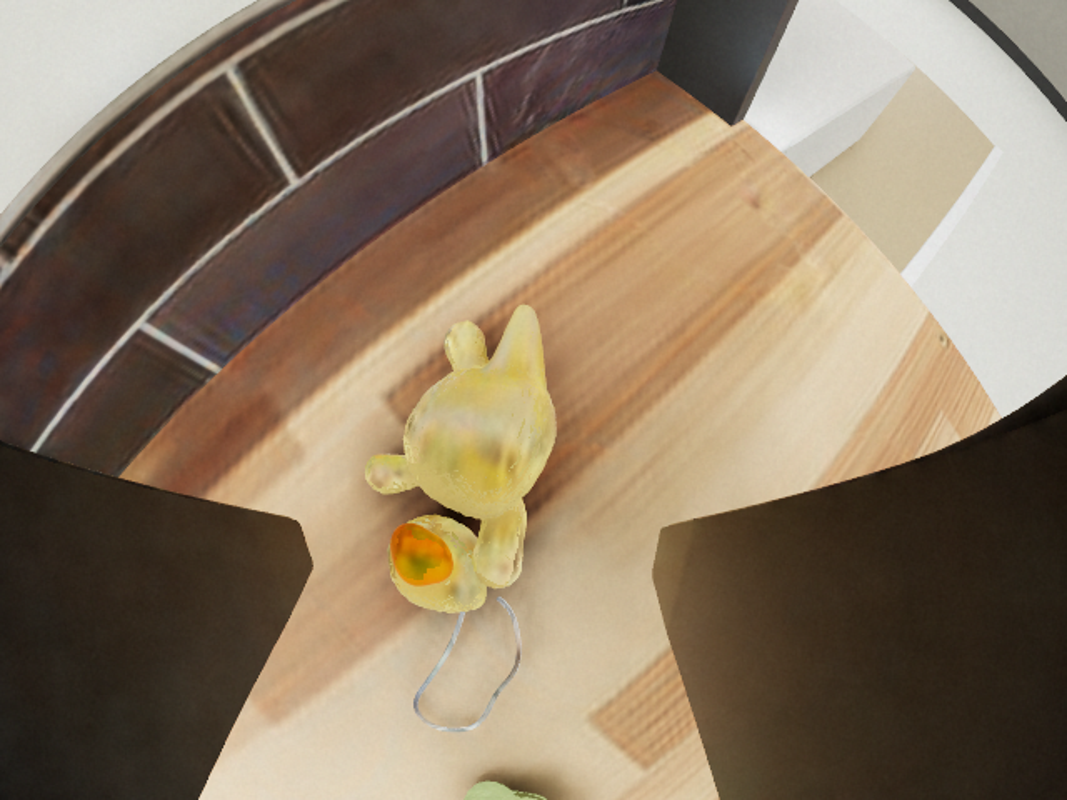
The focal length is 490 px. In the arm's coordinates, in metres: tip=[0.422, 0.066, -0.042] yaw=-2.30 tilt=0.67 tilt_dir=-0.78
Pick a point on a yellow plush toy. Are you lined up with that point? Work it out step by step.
Yellow plush toy: at (484, 417)
Going straight down, the gripper lands at: (487, 541)
Offset right in the picture: about 0.000 m
Offset up in the picture: about 0.029 m
Picture right, in the arm's axes = (cos(yaw), sin(yaw)) = (cos(-2.30), sin(-2.30)) = (-0.666, -0.746)
Picture up, in the arm's axes = (-sin(yaw), cos(yaw)) = (0.746, -0.666)
Move = offset right * picture right + offset up * picture up = 0.000 * (-0.666, -0.746) + 0.029 * (0.746, -0.666) = (0.022, -0.019) m
Target = tip + move = (0.422, 0.066) + (0.022, -0.019) = (0.444, 0.047) m
Length of the move = sqrt(0.022^2 + (-0.019)^2) = 0.029 m
Lined up (within 0.02 m)? 0.029 >= 0.02, so no
